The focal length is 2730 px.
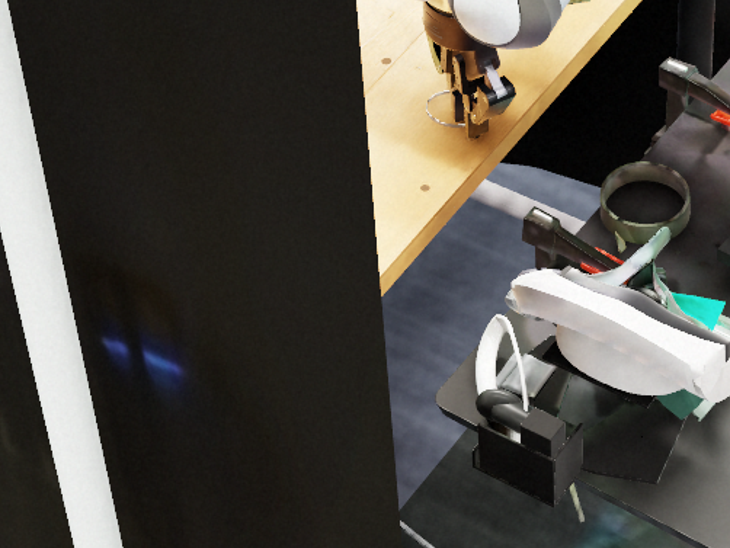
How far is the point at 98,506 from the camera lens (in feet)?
5.623

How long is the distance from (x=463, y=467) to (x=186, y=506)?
1.518 meters

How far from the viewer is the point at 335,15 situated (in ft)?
4.762

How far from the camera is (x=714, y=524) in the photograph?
2239 mm

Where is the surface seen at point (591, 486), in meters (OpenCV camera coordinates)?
(0.189, 0.177, 2.274)

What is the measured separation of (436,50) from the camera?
8.232ft

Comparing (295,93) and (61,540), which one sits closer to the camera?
(295,93)

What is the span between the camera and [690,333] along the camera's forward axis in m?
2.175

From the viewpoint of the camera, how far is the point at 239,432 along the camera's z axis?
1764 mm

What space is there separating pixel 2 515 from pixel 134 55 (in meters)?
0.571

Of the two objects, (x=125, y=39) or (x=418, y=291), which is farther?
(x=418, y=291)

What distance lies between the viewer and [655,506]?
2255mm

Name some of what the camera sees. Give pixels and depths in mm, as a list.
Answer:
- tape roll (611, 220): 2447 mm
- white headset (601, 348): 2194 mm

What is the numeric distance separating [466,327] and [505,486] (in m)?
0.262

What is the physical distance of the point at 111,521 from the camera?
1734 mm

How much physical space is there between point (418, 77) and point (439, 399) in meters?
0.380

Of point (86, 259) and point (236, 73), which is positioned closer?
point (236, 73)

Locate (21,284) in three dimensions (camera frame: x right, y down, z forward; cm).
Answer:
(-19.5, 0.6, 155.8)
